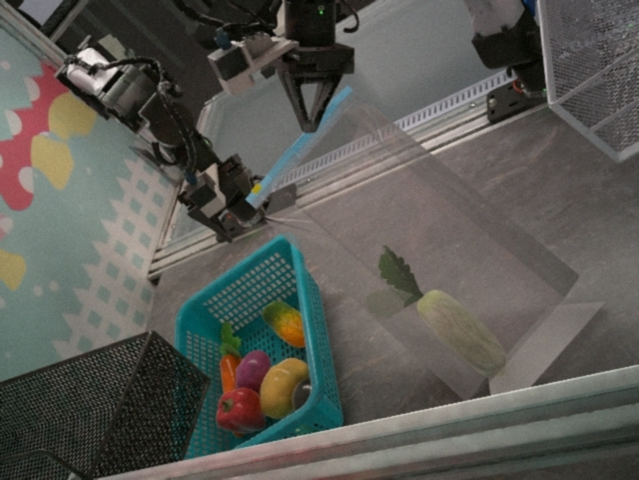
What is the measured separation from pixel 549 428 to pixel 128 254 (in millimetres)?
1355

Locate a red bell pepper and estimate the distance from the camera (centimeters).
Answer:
(250, 419), 107.4 centimeters

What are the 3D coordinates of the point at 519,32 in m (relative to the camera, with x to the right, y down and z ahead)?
(0.280, -0.289, 1.046)

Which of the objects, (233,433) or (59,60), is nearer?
(233,433)

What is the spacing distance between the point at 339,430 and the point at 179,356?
0.290m

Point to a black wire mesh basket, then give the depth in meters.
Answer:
(149,340), 0.668 meters

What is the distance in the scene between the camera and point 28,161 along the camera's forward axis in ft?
4.854

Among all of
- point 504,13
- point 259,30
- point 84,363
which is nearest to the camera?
point 84,363

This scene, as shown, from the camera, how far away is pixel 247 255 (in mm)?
1425

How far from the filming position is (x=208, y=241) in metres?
1.551

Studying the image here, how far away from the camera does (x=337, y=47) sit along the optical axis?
0.813m

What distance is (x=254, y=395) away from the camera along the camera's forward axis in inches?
43.09

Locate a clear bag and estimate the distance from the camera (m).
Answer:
(442,233), 0.847 m

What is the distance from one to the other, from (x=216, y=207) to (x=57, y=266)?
585mm

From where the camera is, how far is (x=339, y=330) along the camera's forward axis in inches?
44.82

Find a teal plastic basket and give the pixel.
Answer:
(316,406)

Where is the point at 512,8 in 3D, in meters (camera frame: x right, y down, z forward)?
(0.267, -0.320, 1.036)

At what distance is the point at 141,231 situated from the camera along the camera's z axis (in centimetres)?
166.1

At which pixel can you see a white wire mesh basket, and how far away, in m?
(556, 31), 0.604 m

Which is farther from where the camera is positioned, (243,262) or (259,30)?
(243,262)

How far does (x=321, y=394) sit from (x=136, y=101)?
47.9 centimetres

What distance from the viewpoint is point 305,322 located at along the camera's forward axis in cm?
102.7
